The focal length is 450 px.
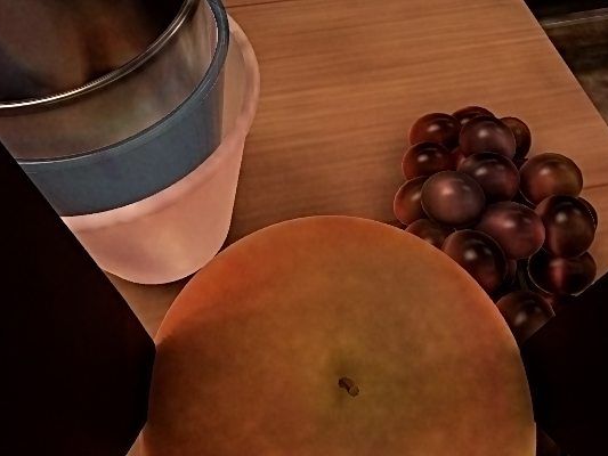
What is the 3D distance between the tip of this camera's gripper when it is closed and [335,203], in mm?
125

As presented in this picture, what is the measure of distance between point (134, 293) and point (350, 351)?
5.10 inches

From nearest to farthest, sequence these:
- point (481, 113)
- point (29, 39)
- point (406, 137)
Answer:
point (29, 39) < point (481, 113) < point (406, 137)

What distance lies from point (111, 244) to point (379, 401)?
0.09m

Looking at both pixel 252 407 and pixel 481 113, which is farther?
pixel 481 113

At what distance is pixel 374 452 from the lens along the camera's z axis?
66 mm

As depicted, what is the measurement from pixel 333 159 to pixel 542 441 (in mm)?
137

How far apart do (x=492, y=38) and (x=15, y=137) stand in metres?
0.25

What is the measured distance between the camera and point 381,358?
74 millimetres

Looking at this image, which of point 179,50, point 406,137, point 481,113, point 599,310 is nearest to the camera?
point 599,310

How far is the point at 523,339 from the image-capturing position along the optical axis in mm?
143

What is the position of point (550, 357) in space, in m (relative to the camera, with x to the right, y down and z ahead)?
(0.040, 0.021, 0.074)

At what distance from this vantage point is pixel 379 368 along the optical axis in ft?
0.24

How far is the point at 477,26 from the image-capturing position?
0.26m

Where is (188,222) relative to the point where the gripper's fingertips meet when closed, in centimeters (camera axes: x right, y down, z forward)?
(-3.9, -2.8, 4.8)

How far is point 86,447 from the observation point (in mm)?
56

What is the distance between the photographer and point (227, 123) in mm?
165

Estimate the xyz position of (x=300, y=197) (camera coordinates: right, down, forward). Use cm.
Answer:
(-0.2, -1.4, 20.3)

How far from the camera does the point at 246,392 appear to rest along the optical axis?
0.226 feet

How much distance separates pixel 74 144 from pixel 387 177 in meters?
0.14

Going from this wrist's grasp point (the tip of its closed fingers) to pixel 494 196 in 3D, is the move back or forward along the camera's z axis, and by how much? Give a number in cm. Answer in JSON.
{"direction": "forward", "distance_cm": 8.6}

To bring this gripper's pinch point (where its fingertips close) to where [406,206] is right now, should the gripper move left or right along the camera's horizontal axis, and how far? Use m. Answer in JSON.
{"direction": "right", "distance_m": 0.036}

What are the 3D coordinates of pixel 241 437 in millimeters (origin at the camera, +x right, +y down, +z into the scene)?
(-9, 31, 66)

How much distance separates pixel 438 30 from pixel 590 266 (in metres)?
0.16

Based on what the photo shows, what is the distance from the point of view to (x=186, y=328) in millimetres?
78

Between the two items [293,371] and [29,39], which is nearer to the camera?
[293,371]

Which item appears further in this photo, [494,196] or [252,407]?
[494,196]
